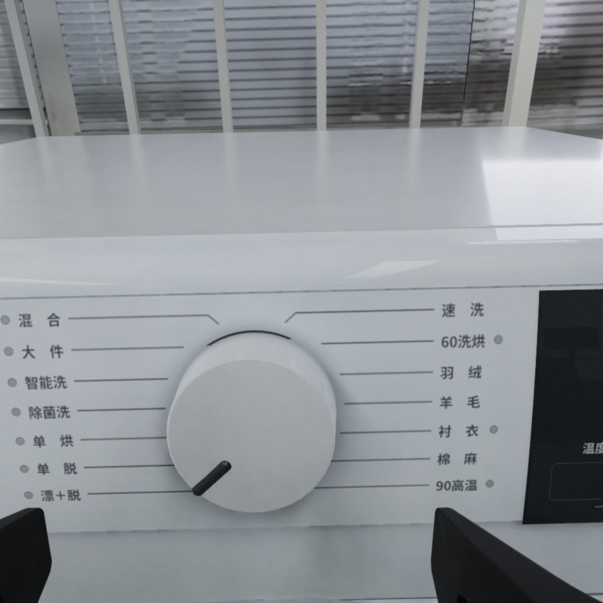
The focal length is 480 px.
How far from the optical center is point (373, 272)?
0.159 meters

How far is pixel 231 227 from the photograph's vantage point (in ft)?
0.616

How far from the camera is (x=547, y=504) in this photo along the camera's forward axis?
6.78 inches

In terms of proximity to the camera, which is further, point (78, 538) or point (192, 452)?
point (78, 538)

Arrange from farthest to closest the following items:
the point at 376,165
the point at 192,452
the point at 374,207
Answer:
the point at 376,165 > the point at 374,207 > the point at 192,452

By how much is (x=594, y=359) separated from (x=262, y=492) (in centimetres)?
11.8

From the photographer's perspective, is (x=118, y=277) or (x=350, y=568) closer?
(x=118, y=277)

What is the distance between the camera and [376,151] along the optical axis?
1.288ft

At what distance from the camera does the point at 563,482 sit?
170mm

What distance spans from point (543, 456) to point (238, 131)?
1.158 m

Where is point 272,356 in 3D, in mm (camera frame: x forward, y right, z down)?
(142, -9, 16)

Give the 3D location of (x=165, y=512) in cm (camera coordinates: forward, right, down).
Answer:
(17.2, -4.9, 7.6)

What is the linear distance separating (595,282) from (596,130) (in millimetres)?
1371

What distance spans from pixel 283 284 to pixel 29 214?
0.437 ft

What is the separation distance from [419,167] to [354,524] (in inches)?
8.88

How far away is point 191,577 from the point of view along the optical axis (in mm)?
182

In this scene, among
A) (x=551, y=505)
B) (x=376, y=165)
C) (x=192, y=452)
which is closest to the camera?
(x=192, y=452)

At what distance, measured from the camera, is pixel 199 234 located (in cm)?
18.2

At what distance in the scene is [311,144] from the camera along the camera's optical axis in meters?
0.449

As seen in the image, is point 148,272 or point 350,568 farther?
point 350,568

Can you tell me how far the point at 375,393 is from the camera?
0.163m

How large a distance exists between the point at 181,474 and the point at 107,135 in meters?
0.541

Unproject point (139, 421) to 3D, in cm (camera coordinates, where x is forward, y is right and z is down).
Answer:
(16.4, -5.6, 4.1)
